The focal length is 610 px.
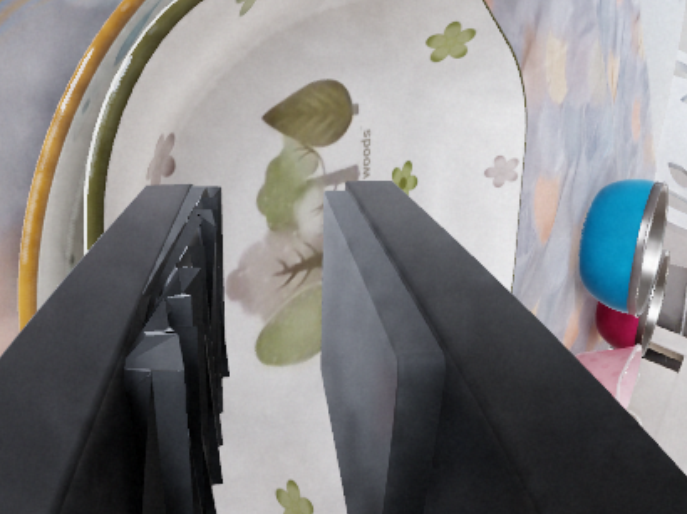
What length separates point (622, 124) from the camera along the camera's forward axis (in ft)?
1.946

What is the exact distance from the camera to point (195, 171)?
0.152 meters

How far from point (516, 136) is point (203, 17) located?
0.162 m

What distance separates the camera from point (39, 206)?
10.1 centimetres

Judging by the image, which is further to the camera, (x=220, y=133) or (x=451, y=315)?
(x=220, y=133)

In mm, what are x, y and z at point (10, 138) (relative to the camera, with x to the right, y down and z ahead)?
(-75, -27, 123)

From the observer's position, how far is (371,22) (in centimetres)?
18.6

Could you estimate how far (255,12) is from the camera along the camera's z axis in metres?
0.136

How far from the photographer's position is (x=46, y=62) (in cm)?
12.5

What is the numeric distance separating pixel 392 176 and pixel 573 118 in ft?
0.877

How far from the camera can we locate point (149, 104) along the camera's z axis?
0.111m

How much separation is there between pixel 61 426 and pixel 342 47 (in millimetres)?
176

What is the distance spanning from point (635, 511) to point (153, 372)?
2.7cm

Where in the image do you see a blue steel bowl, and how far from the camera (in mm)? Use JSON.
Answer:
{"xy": [637, 220], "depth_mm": 462}

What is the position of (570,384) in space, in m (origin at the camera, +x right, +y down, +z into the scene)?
(0.013, 0.007, 0.033)

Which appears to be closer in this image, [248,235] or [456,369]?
[456,369]

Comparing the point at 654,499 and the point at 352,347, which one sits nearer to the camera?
the point at 654,499

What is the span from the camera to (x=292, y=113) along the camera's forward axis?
0.176 m
